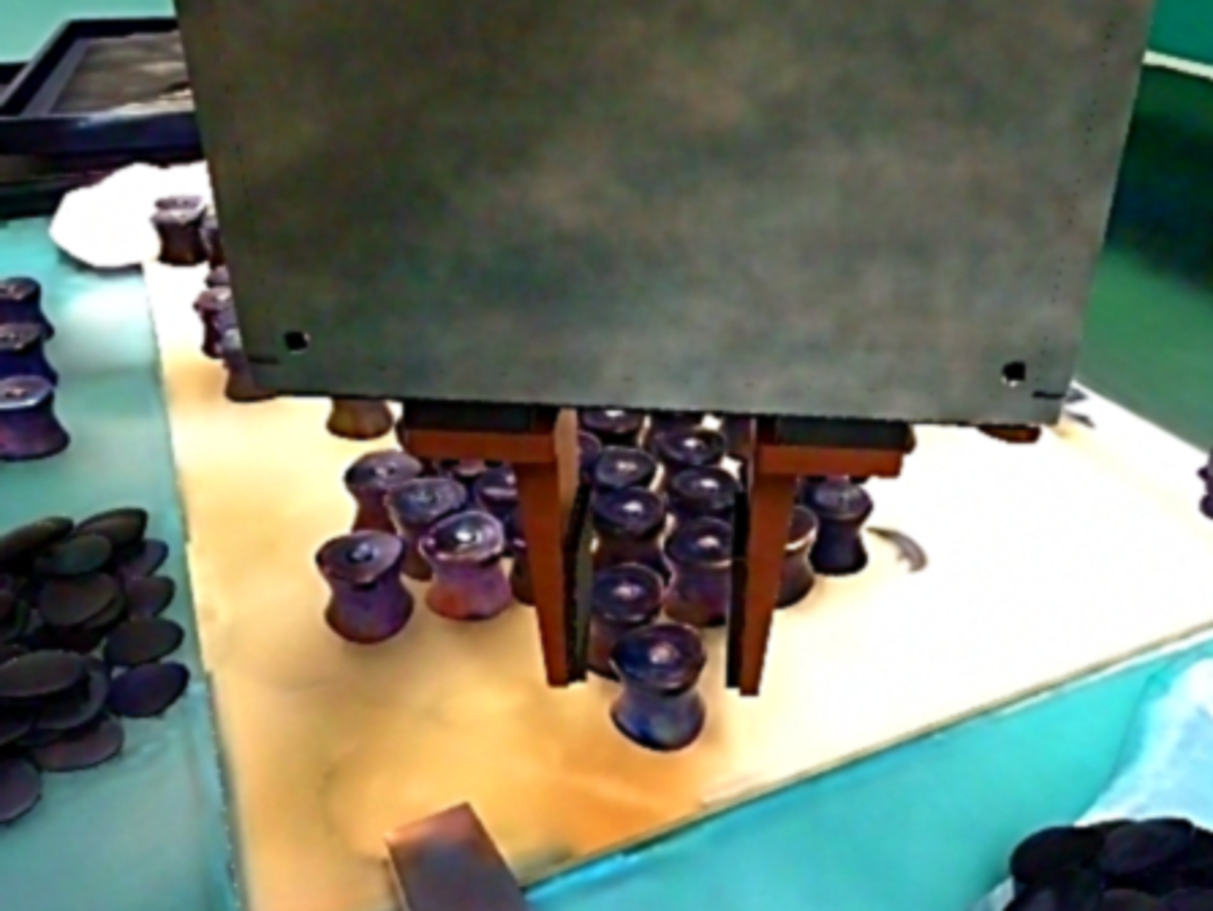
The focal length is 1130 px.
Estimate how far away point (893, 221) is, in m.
0.181
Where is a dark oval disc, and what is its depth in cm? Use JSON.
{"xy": [14, 675], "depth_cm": 26.5}
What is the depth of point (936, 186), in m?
0.177
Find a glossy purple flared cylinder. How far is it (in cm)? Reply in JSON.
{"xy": [376, 613], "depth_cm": 29.8}
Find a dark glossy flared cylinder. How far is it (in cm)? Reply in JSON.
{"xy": [656, 705], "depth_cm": 26.4}
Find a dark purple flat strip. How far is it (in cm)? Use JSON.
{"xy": [469, 909], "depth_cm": 22.9}
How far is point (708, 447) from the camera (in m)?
0.350
